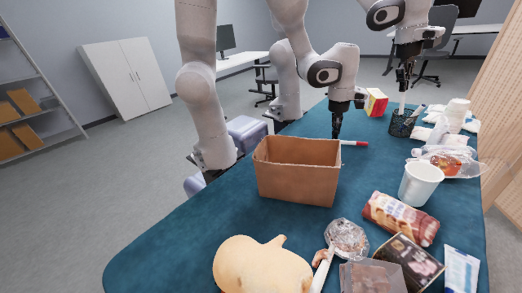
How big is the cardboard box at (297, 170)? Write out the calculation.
Actual size ≈ 22.3 cm
Edge pixels: (254, 167), (338, 173)
Apparent size = √((338 - 254)² + (173 - 167)²) = 84 px
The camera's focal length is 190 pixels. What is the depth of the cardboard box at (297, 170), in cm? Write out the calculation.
Distance = focal length × actual size / apparent size = 190 × 22.3 / 84 = 50.4 cm
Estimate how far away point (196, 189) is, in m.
1.162
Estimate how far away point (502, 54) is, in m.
1.108
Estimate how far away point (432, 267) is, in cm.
36.0
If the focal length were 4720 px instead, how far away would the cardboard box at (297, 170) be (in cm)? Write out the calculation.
Distance = focal length × actual size / apparent size = 4720 × 22.3 / 84 = 1253.0 cm
